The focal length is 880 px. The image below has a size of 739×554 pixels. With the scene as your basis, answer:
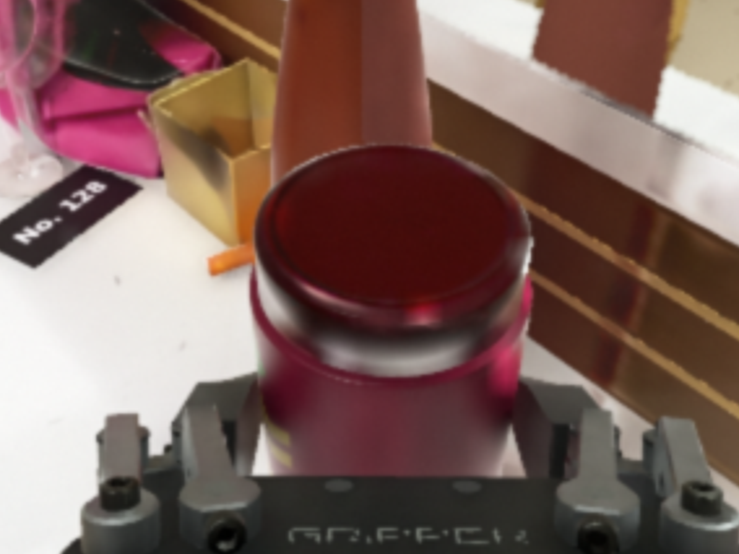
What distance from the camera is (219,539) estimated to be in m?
0.117

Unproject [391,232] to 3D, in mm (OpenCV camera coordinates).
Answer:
(4, -9, 179)

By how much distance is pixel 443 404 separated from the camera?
17.7 centimetres

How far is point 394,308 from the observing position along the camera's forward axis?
0.533 ft

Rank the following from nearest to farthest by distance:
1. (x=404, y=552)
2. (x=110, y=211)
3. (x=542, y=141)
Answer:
(x=404, y=552), (x=542, y=141), (x=110, y=211)

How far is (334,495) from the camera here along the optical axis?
0.446 feet

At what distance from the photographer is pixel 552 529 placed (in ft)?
0.414

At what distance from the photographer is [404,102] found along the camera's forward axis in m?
0.300

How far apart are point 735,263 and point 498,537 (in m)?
0.235

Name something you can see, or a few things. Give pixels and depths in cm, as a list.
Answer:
- black card (48, 224): 49.2 cm

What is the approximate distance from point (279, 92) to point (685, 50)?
0.466 ft

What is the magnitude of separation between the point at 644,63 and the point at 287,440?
0.655ft

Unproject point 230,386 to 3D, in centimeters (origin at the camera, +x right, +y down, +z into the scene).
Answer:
(-3.1, 2.4, 19.5)

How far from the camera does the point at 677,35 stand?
29.7 cm

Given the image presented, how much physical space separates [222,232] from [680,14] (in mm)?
272

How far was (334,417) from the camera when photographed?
181 millimetres

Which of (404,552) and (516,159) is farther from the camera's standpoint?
(516,159)

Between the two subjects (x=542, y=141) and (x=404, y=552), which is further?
(x=542, y=141)
